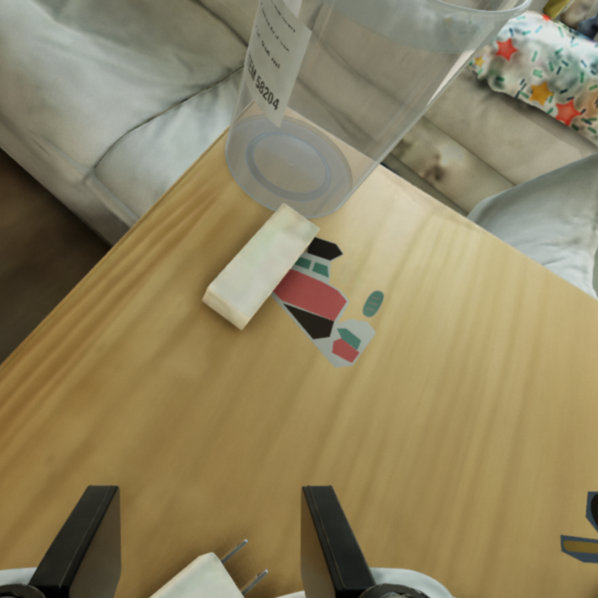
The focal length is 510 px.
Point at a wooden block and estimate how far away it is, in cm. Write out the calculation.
Pixel: (289, 233)
Endpoints: (241, 249), (280, 280)
Size in pixels = √((280 - 241)² + (280 - 249)²) = 50 px
True size ≈ 2.6 cm
Distance from the camera = focal length · true size / size in pixels = 510 · 2.6 / 50 = 26.5 cm
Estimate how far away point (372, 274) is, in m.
0.299
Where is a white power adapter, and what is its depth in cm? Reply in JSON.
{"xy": [201, 574], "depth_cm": 17.5}
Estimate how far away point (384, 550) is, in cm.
22.3
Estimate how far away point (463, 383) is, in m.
0.279
